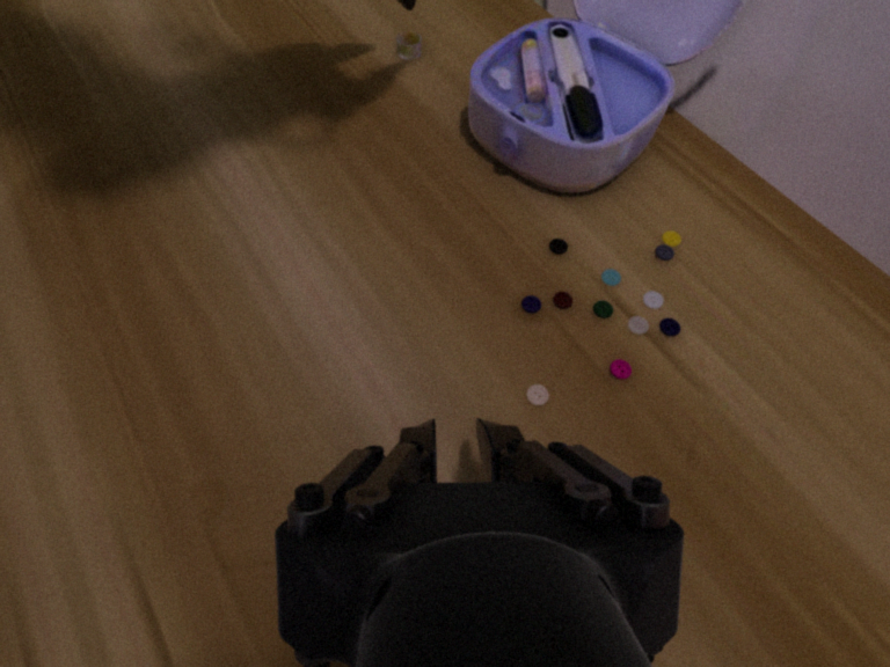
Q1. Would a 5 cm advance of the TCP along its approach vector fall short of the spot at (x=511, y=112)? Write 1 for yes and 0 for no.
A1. 1

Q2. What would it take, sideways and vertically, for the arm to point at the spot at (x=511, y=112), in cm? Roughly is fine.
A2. right 4, up 17

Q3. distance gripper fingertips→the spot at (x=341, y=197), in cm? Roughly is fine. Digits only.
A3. 18

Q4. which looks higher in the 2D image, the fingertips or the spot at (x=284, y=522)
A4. the fingertips

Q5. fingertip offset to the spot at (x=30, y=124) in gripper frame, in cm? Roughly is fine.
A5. left 29, up 17, forward 16

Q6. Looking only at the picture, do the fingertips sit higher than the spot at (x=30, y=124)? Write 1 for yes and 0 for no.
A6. 0

